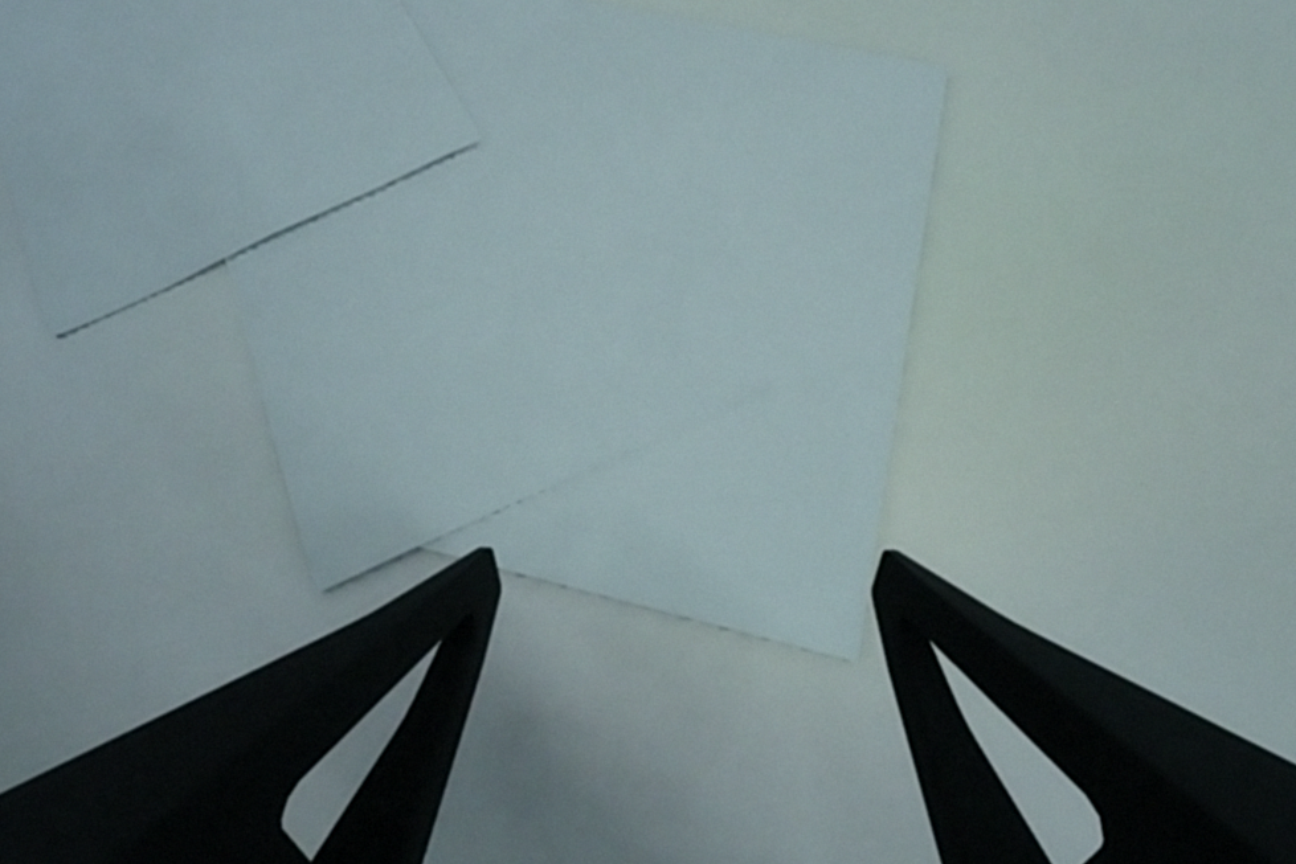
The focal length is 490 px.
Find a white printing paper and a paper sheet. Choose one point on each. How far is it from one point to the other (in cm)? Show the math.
White printing paper: pixel (798, 185), depth ≈ 23.9 cm
Paper sheet: pixel (540, 359), depth ≈ 21.6 cm
Difference across the image ≈ 14.7 cm
Depth difference = 23.9 - 21.6 = 2.3 cm
Straight-line distance = sqrt(difference across the image^2 + depth difference^2) = sqrt(14.7^2 + 2.3^2) = 14.9 cm
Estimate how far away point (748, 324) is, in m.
0.220
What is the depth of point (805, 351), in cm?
21.7
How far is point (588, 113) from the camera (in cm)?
24.9
